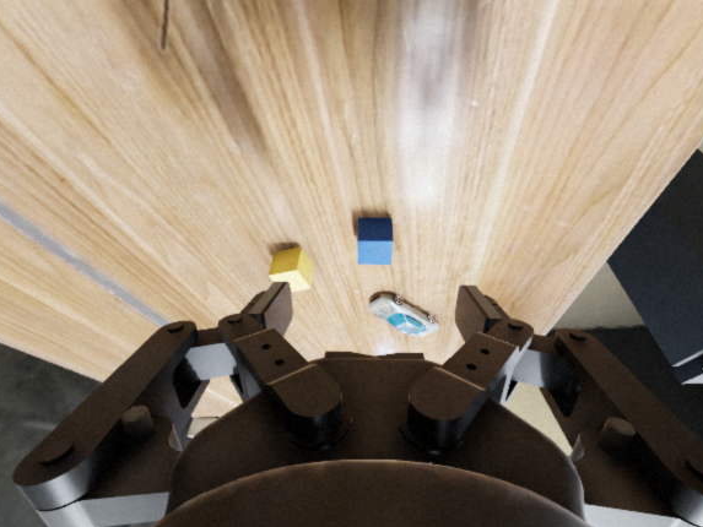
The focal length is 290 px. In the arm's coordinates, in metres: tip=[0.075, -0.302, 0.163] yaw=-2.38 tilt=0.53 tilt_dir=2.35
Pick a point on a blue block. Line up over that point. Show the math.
Blue block: pixel (371, 248)
Going straight down, the gripper lands at: (373, 198)
Error right in the picture ≈ -0.002 m
Error up in the picture ≈ -0.023 m
Picture right, in the arm's axes = (cos(yaw), sin(yaw)) = (cos(-2.38), sin(-2.38)) = (-0.724, -0.690)
Picture up, in the arm's axes = (-sin(yaw), cos(yaw)) = (0.690, -0.724)
Move = error right × picture right + error up × picture up = -0.002 × (-0.724, -0.690) + (-0.023) × (0.690, -0.724) = (-0.014, 0.018) m
Goal = tip + move = (0.075, -0.302) + (-0.014, 0.018) = (0.061, -0.284) m
Length of the move = √((-0.014)² + 0.018²) = 0.023 m
Lined up before the move (within 0.02 m)? 0.023 ≥ 0.02, so no
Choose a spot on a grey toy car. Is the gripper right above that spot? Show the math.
Grey toy car: pixel (404, 311)
Going straight down, the gripper lands at: (373, 198)
Error right in the picture ≈ 0.033 m
Error up in the picture ≈ -0.129 m
Picture right, in the arm's axes = (cos(yaw), sin(yaw)) = (cos(-2.38), sin(-2.38)) = (-0.724, -0.690)
Picture up, in the arm's axes = (-sin(yaw), cos(yaw)) = (0.690, -0.724)
Move = error right × picture right + error up × picture up = 0.033 × (-0.724, -0.690) + (-0.129) × (0.690, -0.724) = (-0.113, 0.071) m
Goal = tip + move = (0.075, -0.302) + (-0.113, 0.071) = (-0.038, -0.231) m
Length of the move = √((-0.113)² + 0.071²) = 0.133 m
Lined up (within 0.02 m)? 0.133 ≥ 0.02, so no
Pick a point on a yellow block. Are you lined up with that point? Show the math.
Yellow block: pixel (297, 269)
Going straight down, the gripper lands at: (373, 198)
Error right in the picture ≈ -0.059 m
Error up in the picture ≈ -0.049 m
Picture right, in the arm's axes = (cos(yaw), sin(yaw)) = (cos(-2.38), sin(-2.38)) = (-0.724, -0.690)
Picture up, in the arm's axes = (-sin(yaw), cos(yaw)) = (0.690, -0.724)
Move = error right × picture right + error up × picture up = -0.059 × (-0.724, -0.690) + (-0.049) × (0.690, -0.724) = (0.009, 0.076) m
Goal = tip + move = (0.075, -0.302) + (0.009, 0.076) = (0.084, -0.226) m
Length of the move = √(0.009² + 0.076²) = 0.077 m
Lined up (within 0.02 m)? 0.077 ≥ 0.02, so no
